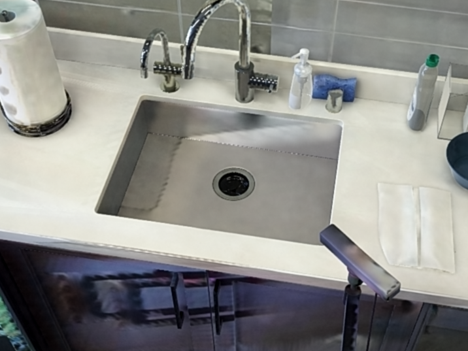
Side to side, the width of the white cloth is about 18 centimetres.
